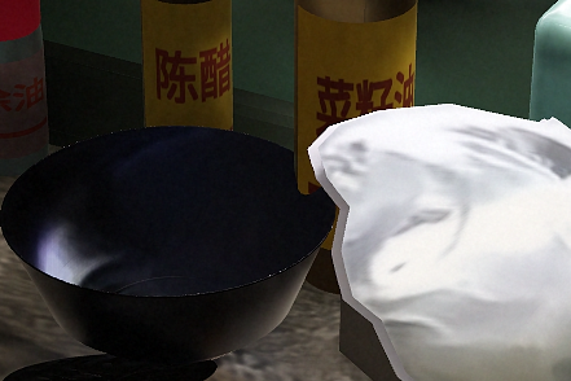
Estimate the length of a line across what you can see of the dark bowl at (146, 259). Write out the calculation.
Actual size ≈ 20.0 cm
Opposite edges: (7, 244), (322, 244)
Apparent size = 322 - 7 = 315 px
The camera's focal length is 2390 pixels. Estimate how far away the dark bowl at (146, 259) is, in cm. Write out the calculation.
Distance from the camera = focal length * actual size / apparent size = 2390 * 20.0 / 315 = 151.7 cm
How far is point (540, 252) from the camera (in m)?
1.362
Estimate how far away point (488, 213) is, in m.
1.350
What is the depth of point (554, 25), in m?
1.418
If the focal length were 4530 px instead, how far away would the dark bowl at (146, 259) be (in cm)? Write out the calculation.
Distance from the camera = focal length * actual size / apparent size = 4530 * 20.0 / 315 = 287.6 cm
